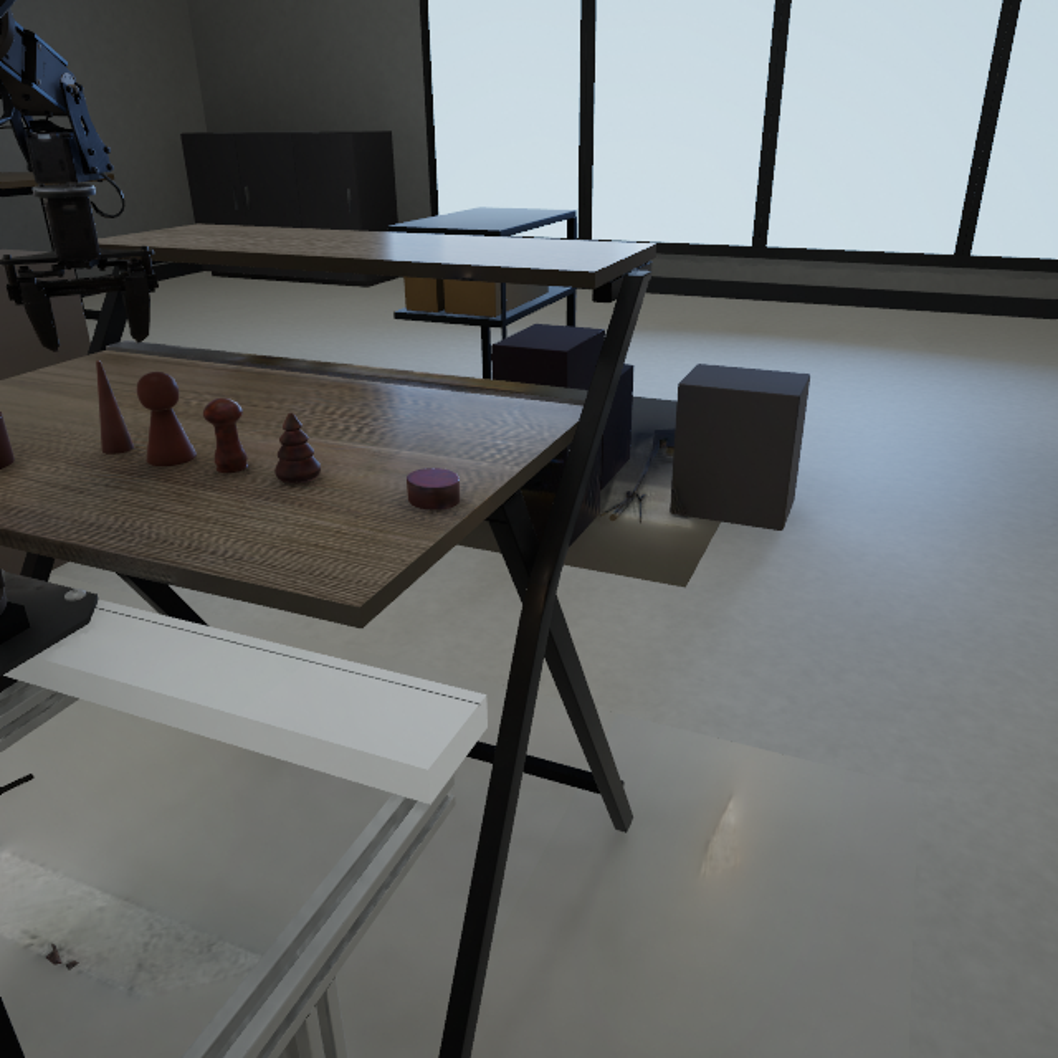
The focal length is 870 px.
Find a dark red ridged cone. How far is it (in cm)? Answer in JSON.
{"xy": [288, 470], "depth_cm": 66.1}
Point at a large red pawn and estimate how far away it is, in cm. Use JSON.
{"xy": [157, 397], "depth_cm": 68.2}
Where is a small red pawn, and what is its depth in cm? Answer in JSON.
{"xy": [222, 422], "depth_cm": 66.8}
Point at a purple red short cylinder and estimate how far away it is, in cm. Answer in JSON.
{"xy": [433, 493], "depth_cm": 61.3}
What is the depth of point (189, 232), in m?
1.078
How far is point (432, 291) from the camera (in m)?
2.313
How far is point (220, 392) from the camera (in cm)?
89.2
